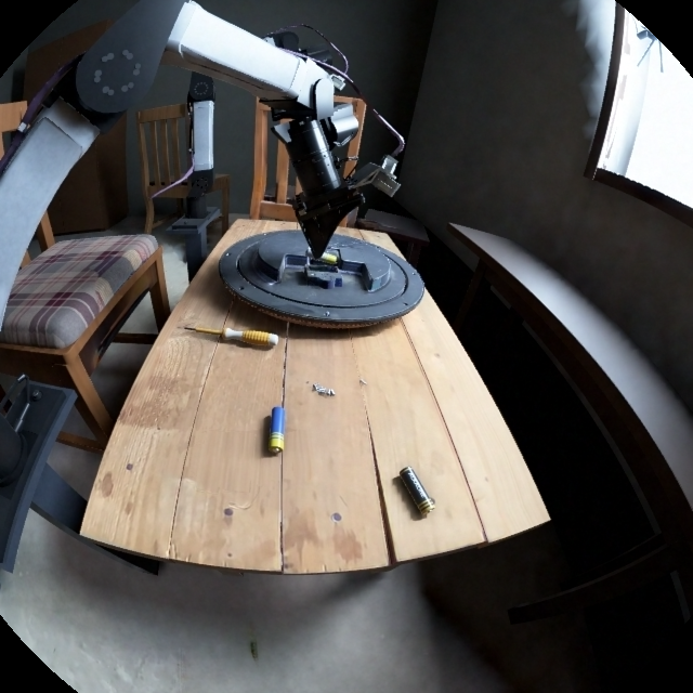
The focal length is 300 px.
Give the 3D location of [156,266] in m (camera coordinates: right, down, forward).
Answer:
(-0.453, -0.190, 0.605)

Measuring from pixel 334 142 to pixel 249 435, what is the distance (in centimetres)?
39.8

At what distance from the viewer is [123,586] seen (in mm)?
377

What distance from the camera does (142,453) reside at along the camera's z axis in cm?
23.8

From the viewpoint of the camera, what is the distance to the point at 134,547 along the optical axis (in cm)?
16.7

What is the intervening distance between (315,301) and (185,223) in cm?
51.3

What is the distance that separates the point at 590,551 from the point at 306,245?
1053 mm

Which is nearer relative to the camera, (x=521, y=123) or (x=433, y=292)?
(x=521, y=123)

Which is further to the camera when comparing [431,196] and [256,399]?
[431,196]

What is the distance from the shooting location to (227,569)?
0.607ft

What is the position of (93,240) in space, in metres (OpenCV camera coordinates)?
(-0.596, -0.249, 0.505)

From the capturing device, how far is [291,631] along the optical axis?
40.9 cm

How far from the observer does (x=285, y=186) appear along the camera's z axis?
1071 millimetres

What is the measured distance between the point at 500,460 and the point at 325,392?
0.740 ft

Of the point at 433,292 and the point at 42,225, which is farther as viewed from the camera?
the point at 433,292

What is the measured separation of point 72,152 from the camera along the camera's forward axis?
11.7 centimetres

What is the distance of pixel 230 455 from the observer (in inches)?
10.35
